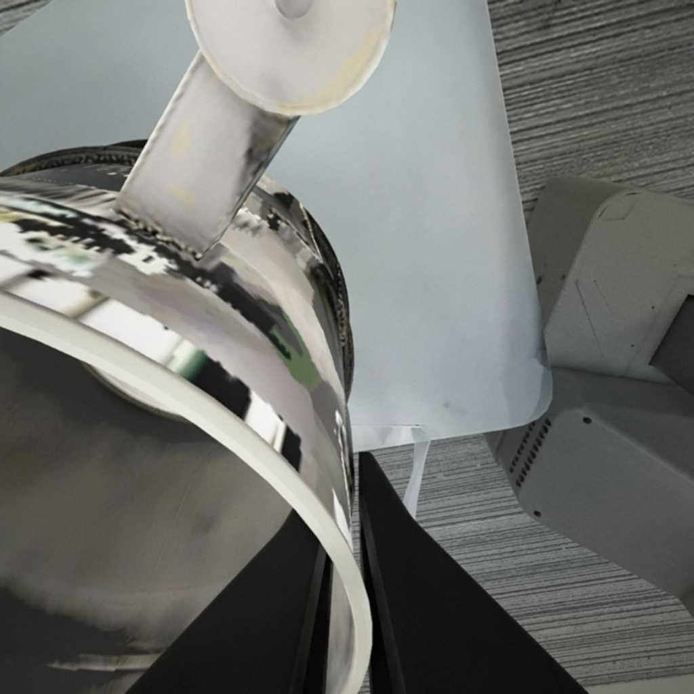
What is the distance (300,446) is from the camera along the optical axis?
72 millimetres

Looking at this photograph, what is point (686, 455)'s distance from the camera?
0.570 meters

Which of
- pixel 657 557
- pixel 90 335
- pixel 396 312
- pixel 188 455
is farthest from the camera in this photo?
pixel 657 557

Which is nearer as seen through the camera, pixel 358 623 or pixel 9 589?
pixel 358 623

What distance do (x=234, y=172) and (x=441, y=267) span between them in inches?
12.89

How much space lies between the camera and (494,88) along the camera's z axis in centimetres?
32.1

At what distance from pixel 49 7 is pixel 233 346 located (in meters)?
0.389

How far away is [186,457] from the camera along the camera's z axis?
0.744 ft

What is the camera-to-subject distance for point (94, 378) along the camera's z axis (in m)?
0.236

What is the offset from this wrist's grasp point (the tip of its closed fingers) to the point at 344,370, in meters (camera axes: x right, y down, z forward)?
(-0.001, -0.024, 0.056)

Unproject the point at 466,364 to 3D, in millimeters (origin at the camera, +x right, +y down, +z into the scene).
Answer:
(119, 18, 432)

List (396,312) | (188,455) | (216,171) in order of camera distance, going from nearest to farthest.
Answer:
1. (216,171)
2. (188,455)
3. (396,312)

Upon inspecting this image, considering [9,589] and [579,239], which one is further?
[579,239]

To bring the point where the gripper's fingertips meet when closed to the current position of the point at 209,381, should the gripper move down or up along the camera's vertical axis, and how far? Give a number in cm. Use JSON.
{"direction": "up", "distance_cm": 2.8}

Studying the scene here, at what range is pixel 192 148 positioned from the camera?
0.069 metres

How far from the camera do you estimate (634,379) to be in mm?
704

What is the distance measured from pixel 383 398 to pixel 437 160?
0.234 meters

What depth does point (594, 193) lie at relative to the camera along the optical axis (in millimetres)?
614

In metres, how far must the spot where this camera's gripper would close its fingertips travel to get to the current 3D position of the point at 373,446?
0.400

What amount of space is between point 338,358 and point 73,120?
33.4 centimetres

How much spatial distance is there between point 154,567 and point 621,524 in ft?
2.158

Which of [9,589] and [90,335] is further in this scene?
[9,589]

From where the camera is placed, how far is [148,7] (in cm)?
29.5

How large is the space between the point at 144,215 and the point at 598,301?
2.310ft

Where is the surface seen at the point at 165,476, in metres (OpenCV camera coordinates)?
(-0.090, 0.064, 0.214)

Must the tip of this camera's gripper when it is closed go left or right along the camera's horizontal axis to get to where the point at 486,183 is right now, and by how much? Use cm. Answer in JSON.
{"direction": "right", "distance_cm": 11.3}

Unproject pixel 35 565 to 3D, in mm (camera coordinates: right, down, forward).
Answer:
(-114, 80, 159)
